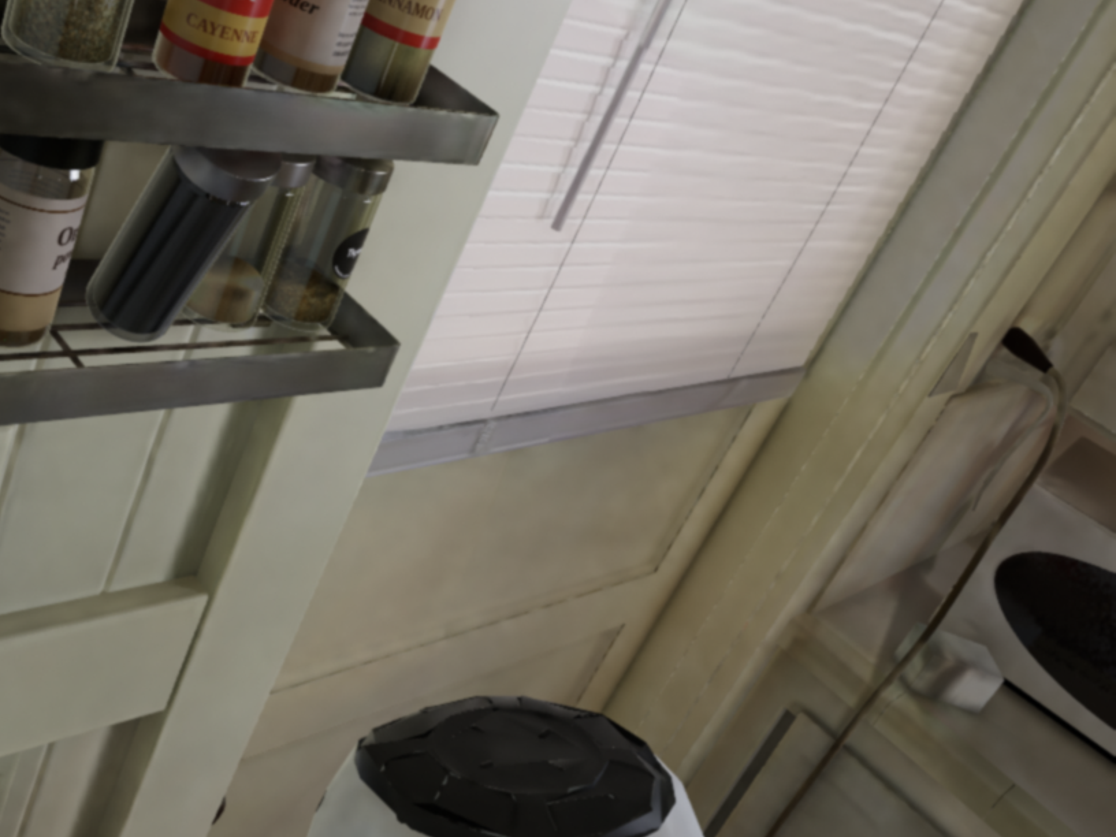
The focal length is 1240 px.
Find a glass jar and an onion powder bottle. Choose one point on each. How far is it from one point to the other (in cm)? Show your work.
Glass jar: at (133, 301), depth ≈ 53.2 cm
Onion powder bottle: at (12, 300), depth ≈ 49.6 cm
Difference in the image plane ≈ 4.0 cm
Depth difference = 53.2 − 49.6 = 3.6 cm
Total distance = √(difference in the image plane² + depth difference²) = √(4.0² + 3.6²) = 5.4 cm
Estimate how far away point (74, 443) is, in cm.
63.6
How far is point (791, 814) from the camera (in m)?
1.62
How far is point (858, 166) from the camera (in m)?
1.22
